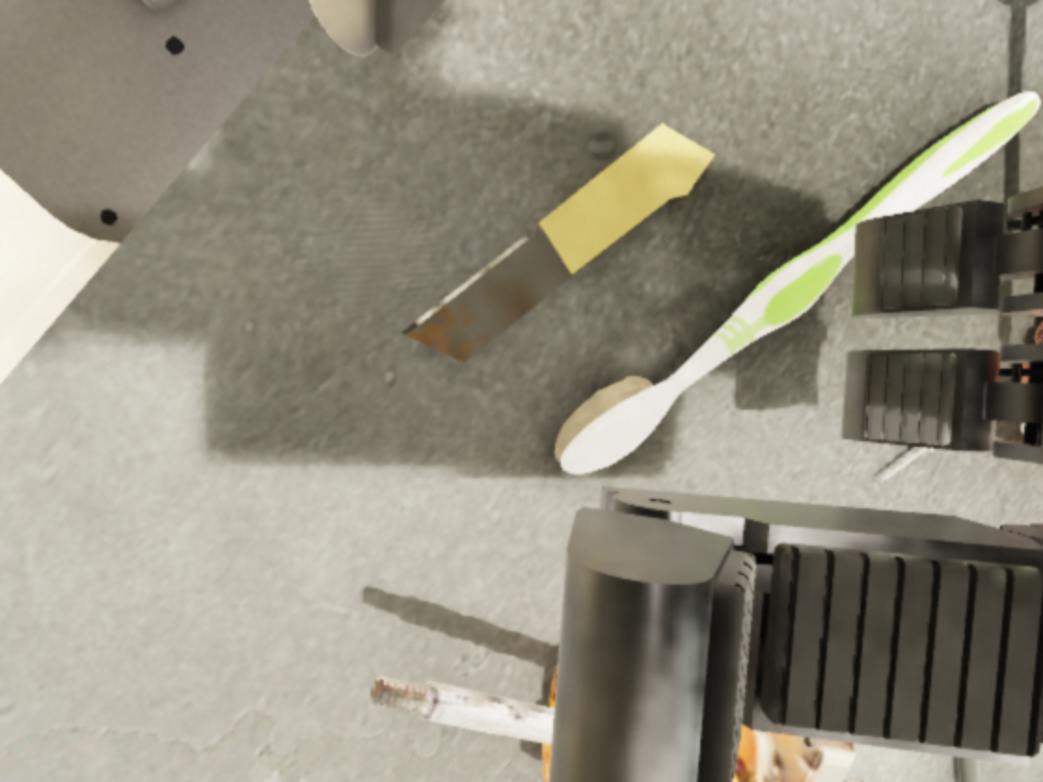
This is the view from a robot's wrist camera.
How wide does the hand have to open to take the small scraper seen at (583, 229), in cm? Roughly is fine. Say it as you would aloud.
two centimetres
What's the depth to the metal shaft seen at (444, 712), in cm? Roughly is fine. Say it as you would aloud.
twelve centimetres
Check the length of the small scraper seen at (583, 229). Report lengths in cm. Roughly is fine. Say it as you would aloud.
ten centimetres
